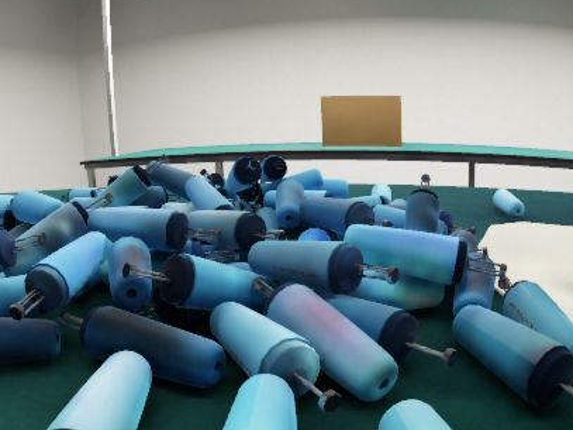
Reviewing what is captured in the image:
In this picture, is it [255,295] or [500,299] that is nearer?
[255,295]

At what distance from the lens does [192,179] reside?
520mm

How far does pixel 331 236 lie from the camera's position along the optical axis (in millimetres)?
572

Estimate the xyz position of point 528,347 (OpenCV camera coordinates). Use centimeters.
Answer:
(13.1, 6.6, 20.5)

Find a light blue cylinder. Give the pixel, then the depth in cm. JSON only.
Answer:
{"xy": [120, 394], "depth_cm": 17.7}

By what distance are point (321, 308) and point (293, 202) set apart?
245 mm

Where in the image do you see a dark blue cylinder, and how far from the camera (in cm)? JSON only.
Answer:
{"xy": [189, 363], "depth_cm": 22.3}

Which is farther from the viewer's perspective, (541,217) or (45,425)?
(541,217)

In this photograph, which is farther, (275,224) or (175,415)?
(275,224)

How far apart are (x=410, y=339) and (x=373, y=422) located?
0.059 m

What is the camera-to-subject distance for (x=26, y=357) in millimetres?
241

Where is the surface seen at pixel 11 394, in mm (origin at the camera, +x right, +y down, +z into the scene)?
(-161, 105, 211)

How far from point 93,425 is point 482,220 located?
0.637m

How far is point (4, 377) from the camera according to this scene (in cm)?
22.8

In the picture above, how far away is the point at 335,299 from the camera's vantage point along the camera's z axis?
283 millimetres

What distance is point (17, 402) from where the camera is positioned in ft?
0.669

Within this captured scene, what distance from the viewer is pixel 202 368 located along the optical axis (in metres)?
0.222

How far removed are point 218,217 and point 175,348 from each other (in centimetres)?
18.3

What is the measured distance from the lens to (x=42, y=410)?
0.654 ft
